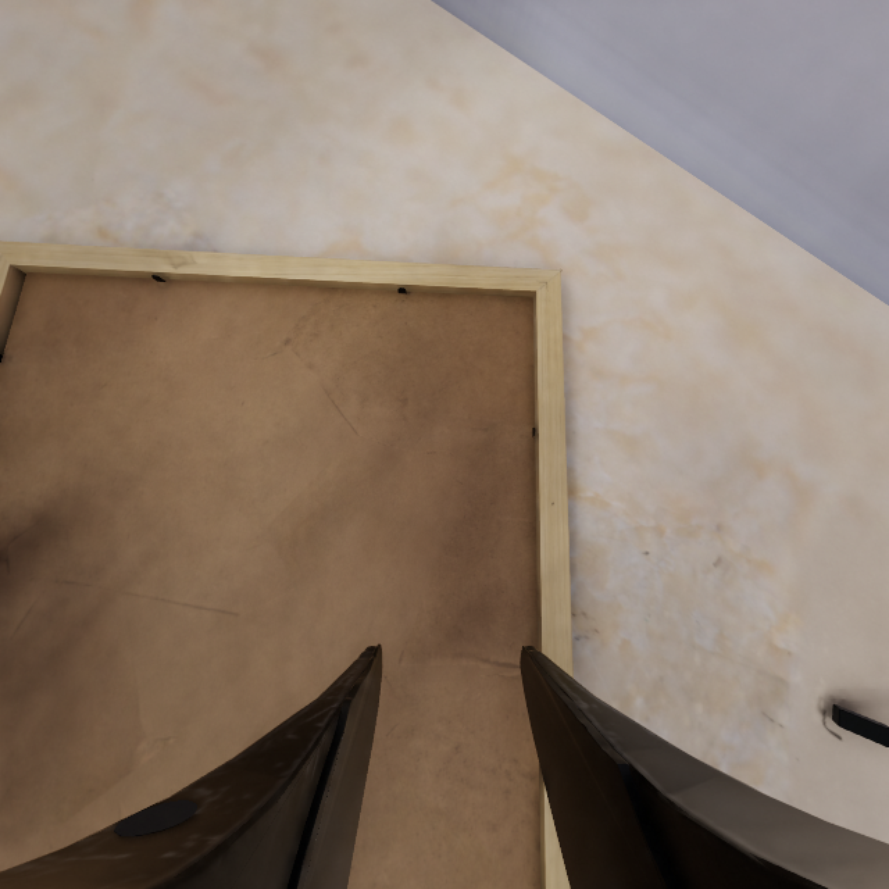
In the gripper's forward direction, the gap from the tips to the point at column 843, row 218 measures 8.1 inches.
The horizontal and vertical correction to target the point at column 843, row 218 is 11.2 inches right and 6.1 inches up.
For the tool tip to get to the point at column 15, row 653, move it 8.4 inches left, 2.1 inches down and 1.0 inches forward.
